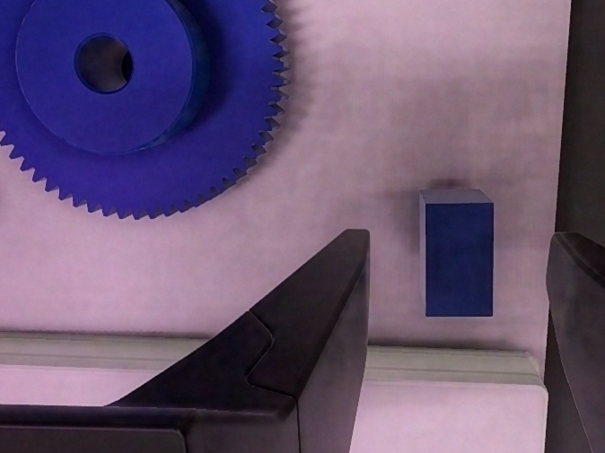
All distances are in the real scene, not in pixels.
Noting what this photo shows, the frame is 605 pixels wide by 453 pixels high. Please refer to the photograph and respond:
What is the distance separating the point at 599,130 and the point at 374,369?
7.2cm

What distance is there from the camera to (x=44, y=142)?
13.6cm

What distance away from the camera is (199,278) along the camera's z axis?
0.148m

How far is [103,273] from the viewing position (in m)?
0.151

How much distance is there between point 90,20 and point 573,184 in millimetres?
106

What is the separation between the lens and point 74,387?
0.467ft

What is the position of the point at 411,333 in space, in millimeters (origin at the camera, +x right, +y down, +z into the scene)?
(25, 24, 145)

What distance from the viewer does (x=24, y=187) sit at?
0.490ft

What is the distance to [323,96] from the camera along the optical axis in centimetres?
13.6

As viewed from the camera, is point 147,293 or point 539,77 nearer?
point 539,77

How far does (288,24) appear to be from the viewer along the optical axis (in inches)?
5.29

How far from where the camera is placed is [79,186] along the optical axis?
0.137 metres

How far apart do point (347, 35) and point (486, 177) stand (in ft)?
0.139

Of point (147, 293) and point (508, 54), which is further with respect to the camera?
point (147, 293)

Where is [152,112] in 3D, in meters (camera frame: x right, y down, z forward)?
(-0.027, -0.021, 0.122)

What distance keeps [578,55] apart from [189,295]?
0.102 m

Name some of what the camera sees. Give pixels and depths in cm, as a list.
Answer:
- small blue block (464,258): 11.3 cm
- large blue gear (78,39): 12.1 cm
